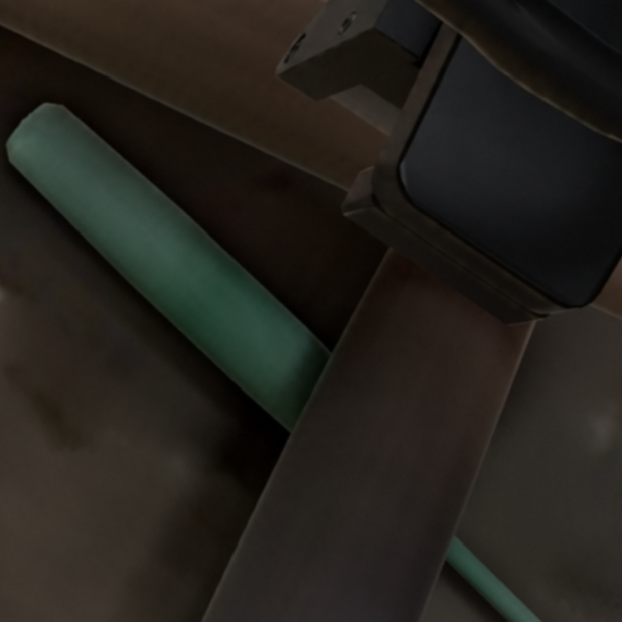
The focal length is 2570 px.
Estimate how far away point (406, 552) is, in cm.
41.3
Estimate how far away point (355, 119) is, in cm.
41.8
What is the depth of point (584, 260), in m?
0.268
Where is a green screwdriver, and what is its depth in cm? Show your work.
Pixel: (231, 295)
Edge pixels: (141, 293), (202, 229)
Apparent size = √((202 − 141)² + (293 − 229)²) = 88 px
Actual size ≈ 1.6 cm
Distance from the camera = focal length × actual size ÷ apparent size = 2570 × 1.6 ÷ 88 = 46.7 cm
